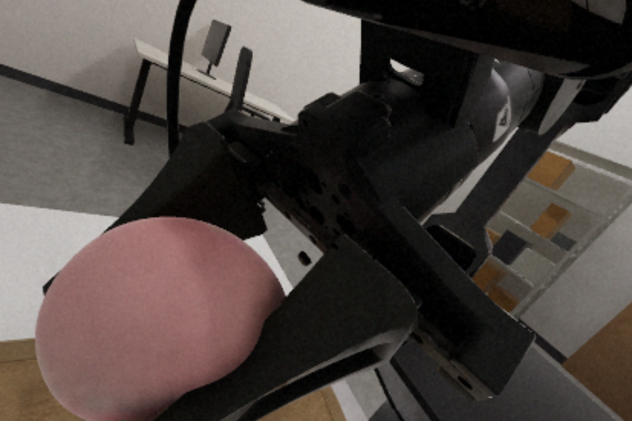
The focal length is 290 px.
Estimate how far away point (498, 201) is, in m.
0.382
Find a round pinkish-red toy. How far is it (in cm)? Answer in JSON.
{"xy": [101, 363], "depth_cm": 5.4}
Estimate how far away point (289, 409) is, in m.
0.291
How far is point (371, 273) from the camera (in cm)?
6.4
